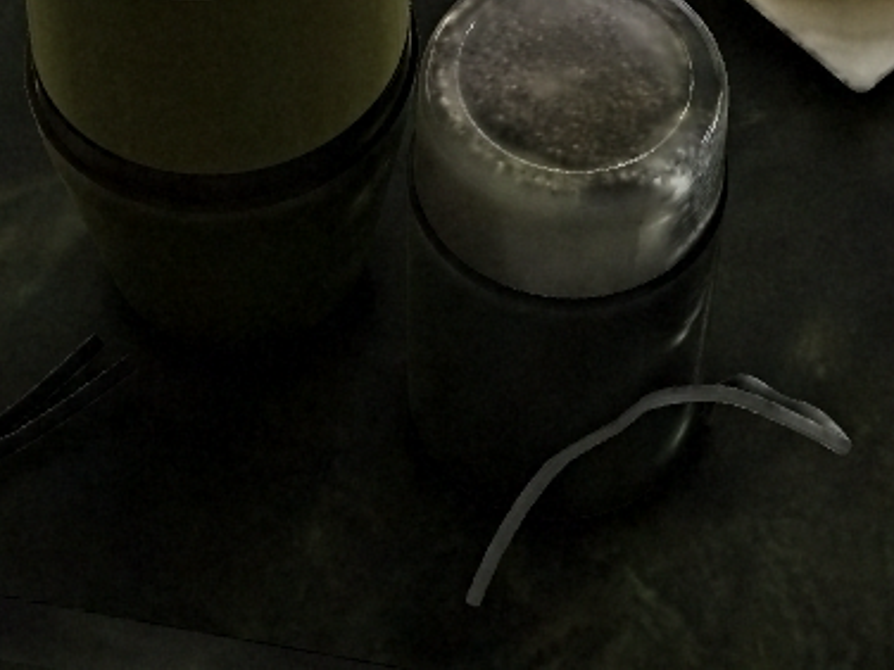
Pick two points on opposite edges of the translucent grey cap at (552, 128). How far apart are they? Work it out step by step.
Physical span ≈ 8.0 cm
Endpoints: (416, 128), (726, 128)
Span in pixels = 726 - 416 = 310 px
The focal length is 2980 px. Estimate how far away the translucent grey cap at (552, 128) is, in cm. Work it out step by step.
Depth = focal length * physical span / span in pixels = 2980 * 8.0 / 310 = 76.9 cm
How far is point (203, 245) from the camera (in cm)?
84.0
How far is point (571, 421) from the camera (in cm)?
84.0
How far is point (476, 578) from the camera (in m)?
0.871
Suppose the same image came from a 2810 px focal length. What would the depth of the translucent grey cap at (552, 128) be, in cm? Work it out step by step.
Depth = focal length * physical span / span in pixels = 2810 * 8.0 / 310 = 72.5 cm
